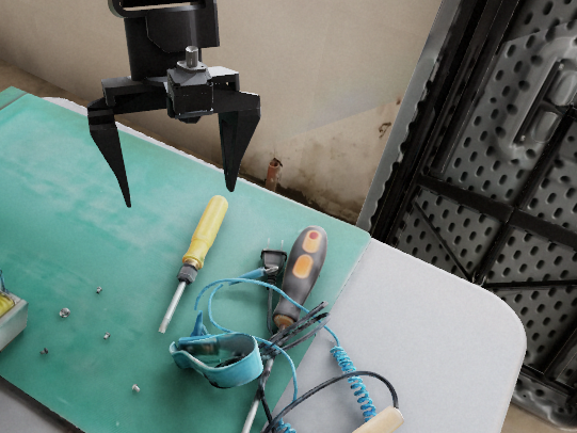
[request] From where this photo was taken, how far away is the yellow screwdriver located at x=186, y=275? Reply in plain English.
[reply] Relative to the camera, the yellow screwdriver located at x=186, y=275 sits at a depth of 46.1 cm.
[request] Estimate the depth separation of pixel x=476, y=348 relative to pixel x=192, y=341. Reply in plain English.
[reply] Along the depth axis, pixel x=476, y=348 lies beyond pixel x=192, y=341 by 6.9 cm.
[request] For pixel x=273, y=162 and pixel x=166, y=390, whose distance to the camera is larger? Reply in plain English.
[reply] As for pixel x=273, y=162 and pixel x=166, y=390, the farther away is pixel x=273, y=162.
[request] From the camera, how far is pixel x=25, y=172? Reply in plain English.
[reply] From the viewpoint of this photo, pixel x=25, y=172 is 54.5 cm away.
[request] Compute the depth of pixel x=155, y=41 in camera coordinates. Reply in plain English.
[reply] The camera depth at pixel x=155, y=41 is 38.1 cm.
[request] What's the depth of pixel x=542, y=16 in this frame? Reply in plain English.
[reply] The distance from the camera to pixel x=542, y=16 is 101.4 cm.
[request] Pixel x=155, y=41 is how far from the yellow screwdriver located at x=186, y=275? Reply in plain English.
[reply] The estimated distance from pixel x=155, y=41 to the yellow screwdriver located at x=186, y=275 is 19.4 cm.
